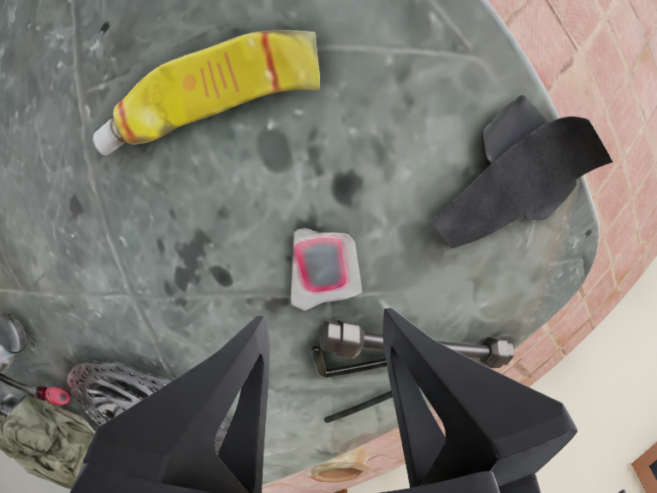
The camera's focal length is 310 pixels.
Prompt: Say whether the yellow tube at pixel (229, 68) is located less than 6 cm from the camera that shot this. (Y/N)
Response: N

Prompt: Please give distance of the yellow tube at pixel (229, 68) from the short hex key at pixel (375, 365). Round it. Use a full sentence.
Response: The real-world distance between the yellow tube at pixel (229, 68) and the short hex key at pixel (375, 365) is approximately 17 cm.

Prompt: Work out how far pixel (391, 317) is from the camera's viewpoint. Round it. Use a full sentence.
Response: The picture puts pixel (391, 317) at a depth of 10 cm.

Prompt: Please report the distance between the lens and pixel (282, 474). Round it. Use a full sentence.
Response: The range from the camera to pixel (282, 474) is 27 cm.

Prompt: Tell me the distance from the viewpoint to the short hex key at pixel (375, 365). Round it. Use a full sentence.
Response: The short hex key at pixel (375, 365) is at a depth of 18 cm.

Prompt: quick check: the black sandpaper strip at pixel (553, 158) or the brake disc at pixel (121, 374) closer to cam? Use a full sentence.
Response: Of the black sandpaper strip at pixel (553, 158) and the brake disc at pixel (121, 374), the one in front from the camera's view is the black sandpaper strip.

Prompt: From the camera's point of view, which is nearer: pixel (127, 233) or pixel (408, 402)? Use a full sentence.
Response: Between pixel (127, 233) and pixel (408, 402), the one more in the foreground is pixel (408, 402).

